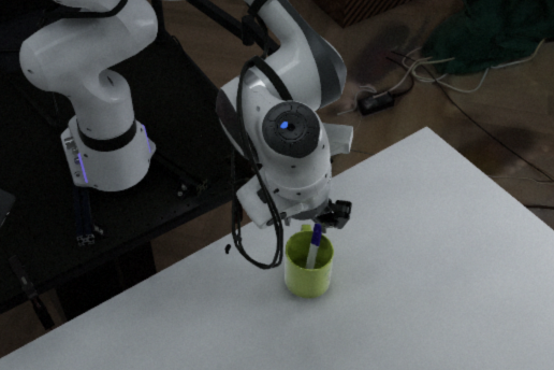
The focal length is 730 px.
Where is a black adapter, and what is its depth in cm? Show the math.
Pixel: (370, 109)
Opposite edges: (357, 110), (393, 98)
Span in the image = √((393 - 357)² + (110 - 98)²) = 38 px
Actual span ≈ 13.6 cm
Distance = focal length × actual span / span in the image = 730 × 13.6 / 38 = 261.3 cm
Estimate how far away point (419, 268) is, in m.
1.357
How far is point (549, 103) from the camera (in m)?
2.582
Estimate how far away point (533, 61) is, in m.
2.737
